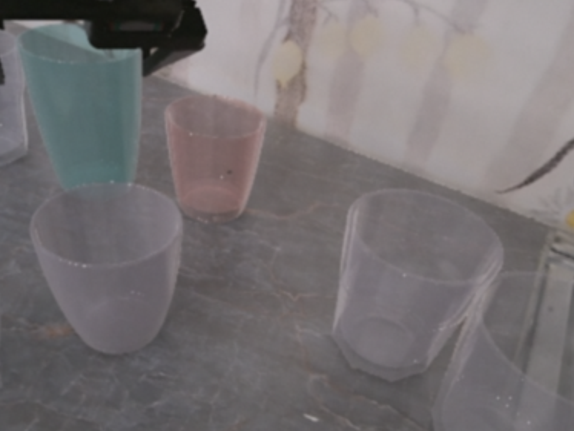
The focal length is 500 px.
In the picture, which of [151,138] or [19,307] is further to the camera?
[151,138]

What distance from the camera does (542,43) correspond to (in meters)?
0.464

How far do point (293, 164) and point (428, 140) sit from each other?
154mm

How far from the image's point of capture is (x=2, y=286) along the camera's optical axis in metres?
0.314

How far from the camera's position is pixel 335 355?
1.001 feet

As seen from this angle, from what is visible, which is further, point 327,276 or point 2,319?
point 327,276

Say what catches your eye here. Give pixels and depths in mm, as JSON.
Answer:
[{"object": "pink glass", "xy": [234, 140], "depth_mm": 349}]

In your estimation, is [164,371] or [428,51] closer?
[164,371]

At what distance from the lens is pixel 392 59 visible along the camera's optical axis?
1.742 feet

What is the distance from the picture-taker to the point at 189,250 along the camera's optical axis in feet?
1.207

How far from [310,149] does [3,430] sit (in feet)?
1.232

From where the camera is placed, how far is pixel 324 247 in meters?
0.393

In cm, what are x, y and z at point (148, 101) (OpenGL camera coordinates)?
(-15.3, 12.2, -56.4)

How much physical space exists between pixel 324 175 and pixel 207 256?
0.550 feet

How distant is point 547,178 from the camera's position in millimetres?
500

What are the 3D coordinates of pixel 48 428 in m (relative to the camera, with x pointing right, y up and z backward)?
(-0.121, -0.108, -0.240)

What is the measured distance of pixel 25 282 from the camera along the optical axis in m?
0.319

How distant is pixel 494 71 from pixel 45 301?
0.436 m
